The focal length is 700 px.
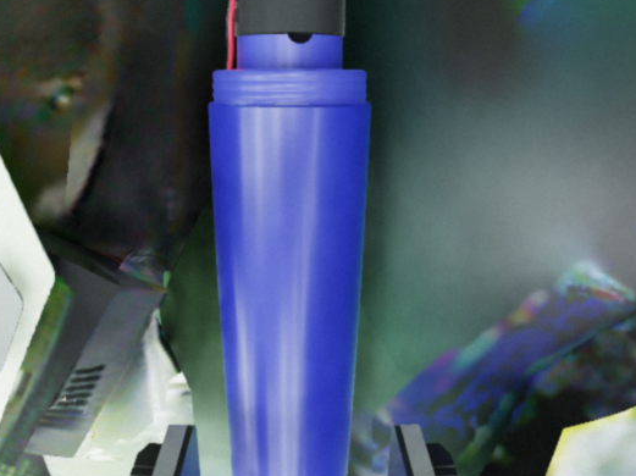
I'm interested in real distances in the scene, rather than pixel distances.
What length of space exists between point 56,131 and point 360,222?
0.247ft

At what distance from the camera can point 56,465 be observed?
0.207 meters

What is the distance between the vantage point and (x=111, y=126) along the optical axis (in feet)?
0.509

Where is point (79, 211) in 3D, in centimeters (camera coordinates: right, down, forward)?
(-5.4, -0.7, 15.5)

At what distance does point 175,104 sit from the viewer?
175mm

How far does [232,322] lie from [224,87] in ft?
0.190

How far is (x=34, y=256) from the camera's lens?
0.133 metres

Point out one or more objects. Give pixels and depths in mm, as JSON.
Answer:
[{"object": "blue tube", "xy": [294, 302], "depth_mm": 165}]

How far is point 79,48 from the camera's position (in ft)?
0.503

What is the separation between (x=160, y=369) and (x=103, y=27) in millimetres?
92

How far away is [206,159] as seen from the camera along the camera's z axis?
19.3cm

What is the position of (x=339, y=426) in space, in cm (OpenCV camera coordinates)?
(0.6, 5.0, 18.2)

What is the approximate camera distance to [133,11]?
0.168 m

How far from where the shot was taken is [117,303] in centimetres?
15.5
